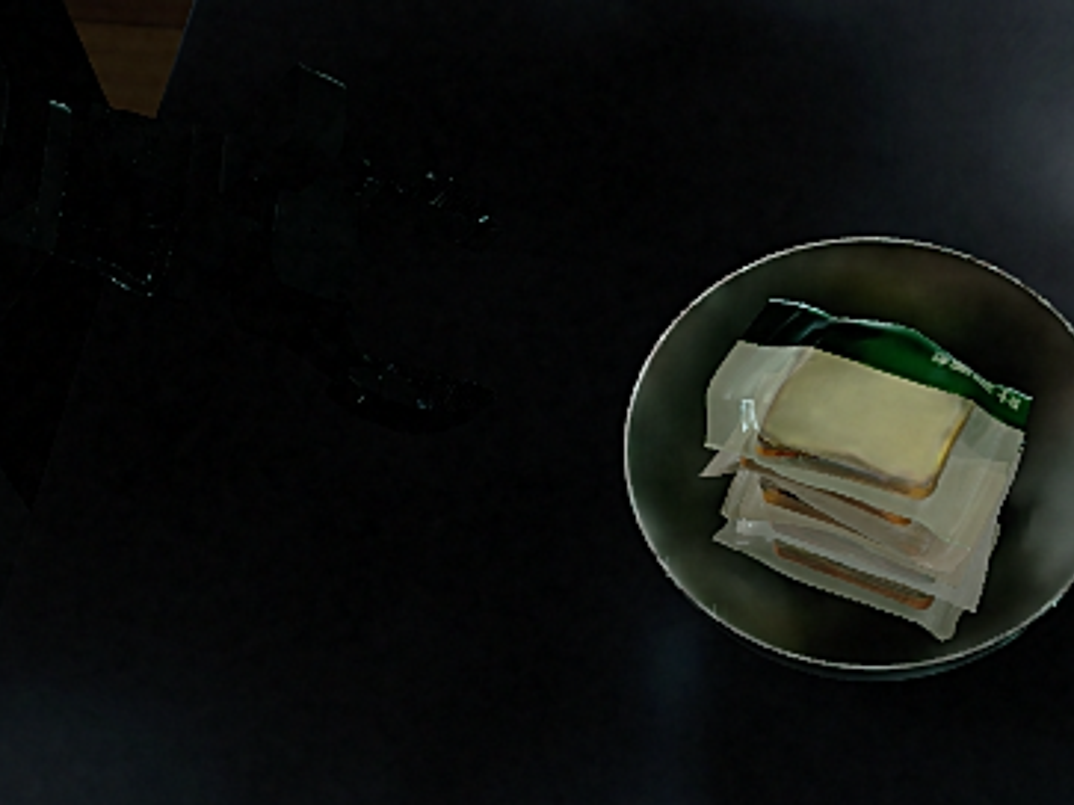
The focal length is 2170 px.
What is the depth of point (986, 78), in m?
1.55
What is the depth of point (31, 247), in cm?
104.7
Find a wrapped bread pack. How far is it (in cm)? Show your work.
Location: (921, 460)
Opposite edges: (728, 355), (1011, 469)
Apparent span = sqrt((1011 - 728)^2 + (469 - 355)^2) = 305 px
Actual span: about 17.4 cm
Distance = focal length * actual span / apparent span = 2170 * 17.4 / 305 = 123.8 cm
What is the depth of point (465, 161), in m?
1.54
